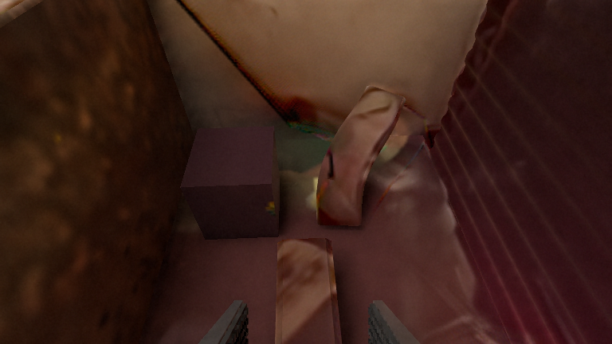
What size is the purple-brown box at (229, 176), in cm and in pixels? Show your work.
Actual span ~ 8.9 cm
Endpoints: (228, 127), (231, 238)
Apparent span = sqrt((231 - 228)**2 + (238 - 127)**2) = 111 px
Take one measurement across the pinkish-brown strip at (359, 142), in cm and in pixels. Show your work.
Actual span ~ 12.8 cm
Endpoints: (330, 225), (379, 88)
Apparent span = sqrt((379 - 330)**2 + (225 - 88)**2) = 145 px
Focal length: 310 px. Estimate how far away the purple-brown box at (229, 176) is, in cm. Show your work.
Distance from the camera = focal length * actual span / apparent span = 310 * 8.9 / 111 = 24.9 cm
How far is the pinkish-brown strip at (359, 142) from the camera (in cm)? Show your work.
Distance from the camera = focal length * actual span / apparent span = 310 * 12.8 / 145 = 27.4 cm
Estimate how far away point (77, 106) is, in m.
0.156
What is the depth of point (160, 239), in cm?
24.4
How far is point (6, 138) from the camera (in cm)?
11.8
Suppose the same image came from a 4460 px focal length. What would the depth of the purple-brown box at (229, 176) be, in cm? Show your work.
Distance from the camera = focal length * actual span / apparent span = 4460 * 8.9 / 111 = 357.6 cm
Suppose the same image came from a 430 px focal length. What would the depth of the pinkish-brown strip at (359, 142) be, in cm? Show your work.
Distance from the camera = focal length * actual span / apparent span = 430 * 12.8 / 145 = 38.0 cm
